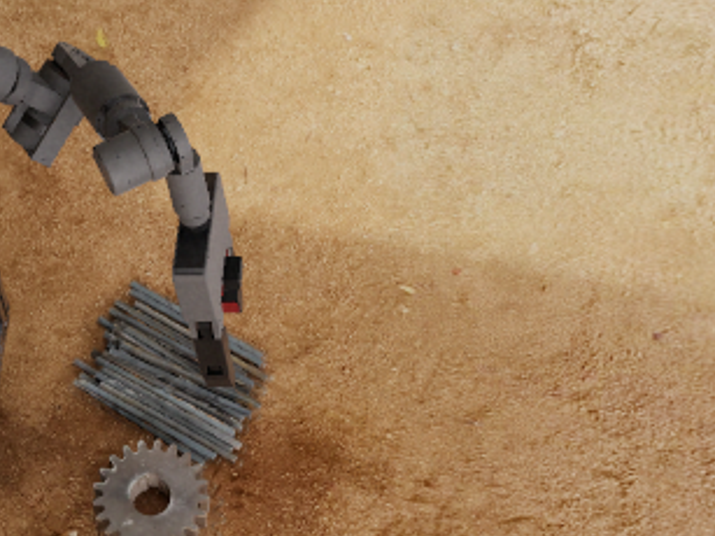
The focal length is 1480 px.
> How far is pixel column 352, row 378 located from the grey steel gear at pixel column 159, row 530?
Somewhere around 42 centimetres.
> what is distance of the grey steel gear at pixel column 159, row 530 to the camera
Roughly 222 centimetres.
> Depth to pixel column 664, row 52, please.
273 centimetres or so.
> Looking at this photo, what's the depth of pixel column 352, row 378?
Somewhere near 243 centimetres.
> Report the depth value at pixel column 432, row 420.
Approximately 241 centimetres.
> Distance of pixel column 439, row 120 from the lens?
Depth: 263 centimetres.
